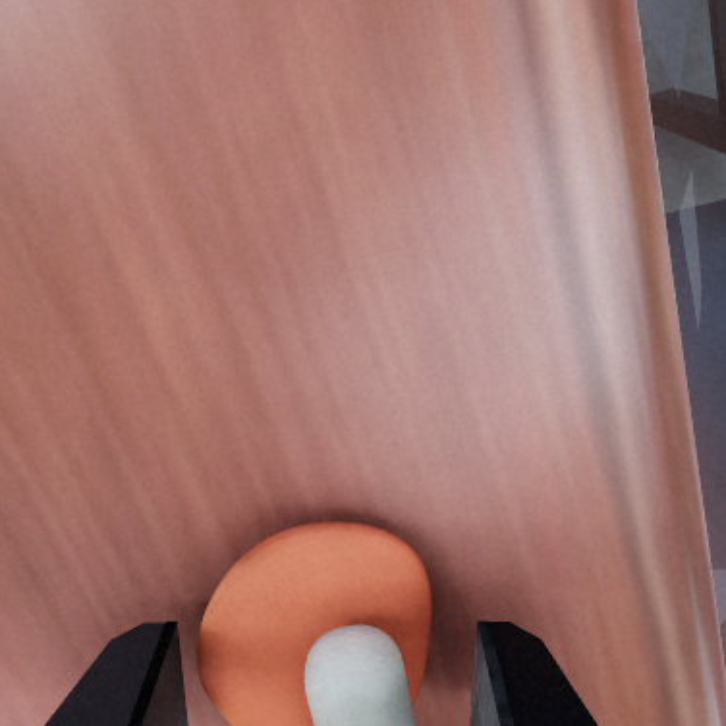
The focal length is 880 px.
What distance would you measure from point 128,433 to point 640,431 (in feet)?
0.271

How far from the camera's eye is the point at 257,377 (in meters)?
0.139

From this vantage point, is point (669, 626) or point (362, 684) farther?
point (669, 626)

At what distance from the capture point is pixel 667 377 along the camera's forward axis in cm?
14.0

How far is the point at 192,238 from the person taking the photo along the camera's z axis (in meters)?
0.130

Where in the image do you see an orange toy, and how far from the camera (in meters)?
(350, 665), 0.132 meters

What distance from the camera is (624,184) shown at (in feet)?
0.420

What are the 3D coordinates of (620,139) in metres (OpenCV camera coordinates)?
(0.036, -0.031, 0.126)

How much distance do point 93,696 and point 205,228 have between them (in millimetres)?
71

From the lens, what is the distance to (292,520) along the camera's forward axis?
0.148 metres

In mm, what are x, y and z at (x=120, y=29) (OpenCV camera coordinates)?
(-32, -44, 120)

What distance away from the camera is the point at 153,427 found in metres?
0.142

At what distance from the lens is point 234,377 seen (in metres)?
0.139

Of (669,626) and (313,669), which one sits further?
(669,626)

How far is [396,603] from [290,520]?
2.3 cm

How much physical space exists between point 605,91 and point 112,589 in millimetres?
113

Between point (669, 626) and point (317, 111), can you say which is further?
point (669, 626)

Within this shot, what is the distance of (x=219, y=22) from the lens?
0.393 ft
